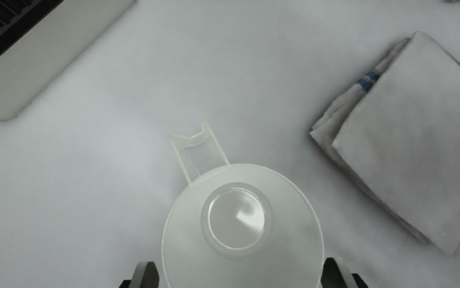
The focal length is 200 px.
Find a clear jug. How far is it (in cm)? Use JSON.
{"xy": [258, 227], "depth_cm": 18.1}
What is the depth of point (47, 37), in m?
0.186
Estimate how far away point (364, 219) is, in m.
0.184
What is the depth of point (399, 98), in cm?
18.2
